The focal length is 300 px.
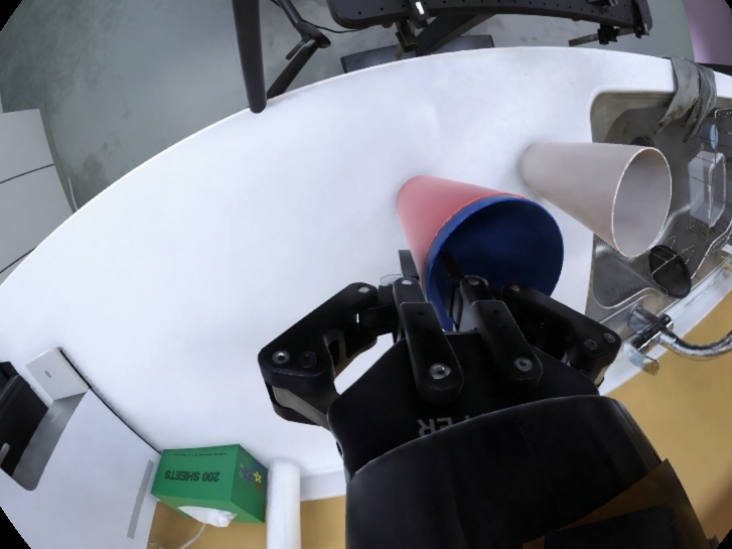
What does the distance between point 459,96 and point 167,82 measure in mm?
1173

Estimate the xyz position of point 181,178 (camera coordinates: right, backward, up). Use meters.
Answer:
(-0.189, -0.262, 0.097)

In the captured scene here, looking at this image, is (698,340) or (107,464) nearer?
(107,464)

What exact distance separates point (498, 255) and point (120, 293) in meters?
0.44

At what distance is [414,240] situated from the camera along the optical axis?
0.19 m

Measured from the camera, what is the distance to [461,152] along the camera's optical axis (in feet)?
0.93

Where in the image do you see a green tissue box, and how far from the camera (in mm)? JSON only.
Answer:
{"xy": [218, 486], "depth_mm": 388}

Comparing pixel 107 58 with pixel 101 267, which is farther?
pixel 107 58

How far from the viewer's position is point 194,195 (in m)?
0.27

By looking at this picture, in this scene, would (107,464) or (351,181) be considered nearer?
(351,181)

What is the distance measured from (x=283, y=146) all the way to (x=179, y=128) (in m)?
1.02

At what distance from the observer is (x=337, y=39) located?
859 mm

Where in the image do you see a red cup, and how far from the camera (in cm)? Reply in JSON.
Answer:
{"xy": [437, 200], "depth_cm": 18.2}

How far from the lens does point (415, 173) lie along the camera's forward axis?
0.952ft

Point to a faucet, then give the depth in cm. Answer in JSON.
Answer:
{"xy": [645, 320], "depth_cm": 42.5}

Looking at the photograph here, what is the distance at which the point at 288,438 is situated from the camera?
467mm

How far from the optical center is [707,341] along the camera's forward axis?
1.298 ft

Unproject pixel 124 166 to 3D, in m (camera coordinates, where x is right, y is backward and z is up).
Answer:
(-1.023, -0.946, 0.446)

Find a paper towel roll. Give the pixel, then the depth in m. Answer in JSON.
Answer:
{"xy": [287, 520], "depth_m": 0.393}

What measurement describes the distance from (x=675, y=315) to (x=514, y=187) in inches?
27.49

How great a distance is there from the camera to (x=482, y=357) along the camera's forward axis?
0.09 m
